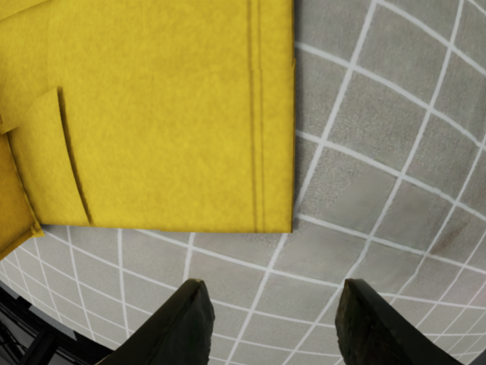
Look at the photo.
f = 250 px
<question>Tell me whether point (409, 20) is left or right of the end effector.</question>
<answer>right</answer>
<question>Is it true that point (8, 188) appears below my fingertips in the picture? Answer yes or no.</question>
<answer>no</answer>
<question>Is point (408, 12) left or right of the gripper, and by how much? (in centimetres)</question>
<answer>6.4 right</answer>
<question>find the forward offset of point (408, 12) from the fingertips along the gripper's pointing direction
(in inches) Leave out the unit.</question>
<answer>2.0</answer>
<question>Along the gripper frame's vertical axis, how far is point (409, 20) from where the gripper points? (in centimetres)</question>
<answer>10.8 up</answer>
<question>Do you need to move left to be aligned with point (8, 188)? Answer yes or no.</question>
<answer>yes</answer>
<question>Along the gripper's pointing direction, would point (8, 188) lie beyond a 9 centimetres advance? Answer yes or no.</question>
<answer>no</answer>
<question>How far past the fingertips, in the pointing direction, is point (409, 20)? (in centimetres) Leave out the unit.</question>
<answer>5.1</answer>
